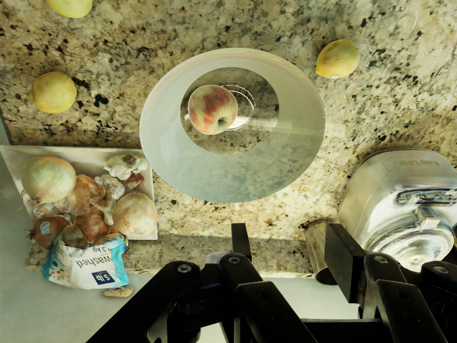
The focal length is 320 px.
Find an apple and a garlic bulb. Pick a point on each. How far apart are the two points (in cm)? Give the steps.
Apple: at (217, 104), depth ≈ 49.9 cm
Garlic bulb: at (114, 190), depth ≈ 63.6 cm
Gap in the image plane ≈ 25.1 cm
Depth gap = 63.6 − 49.9 = 13.7 cm
Total distance = √(gap in the image plane² + depth gap²) = √(25.1² + 13.7²) = 28.6 cm
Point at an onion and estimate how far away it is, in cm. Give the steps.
Pixel: (51, 171)
Opposite edges: (46, 203), (49, 155)
Span in the image = √((49 − 46)² + (203 − 155)²) = 48 px
Real span ≈ 8.6 cm
Depth = focal length × real span ÷ span in the image = 320 × 8.6 ÷ 48 = 57.3 cm
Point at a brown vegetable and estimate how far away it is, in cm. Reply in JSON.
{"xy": [78, 201], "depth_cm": 63.9}
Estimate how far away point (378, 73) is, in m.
0.565
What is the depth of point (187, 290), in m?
0.107
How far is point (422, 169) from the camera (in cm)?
60.0
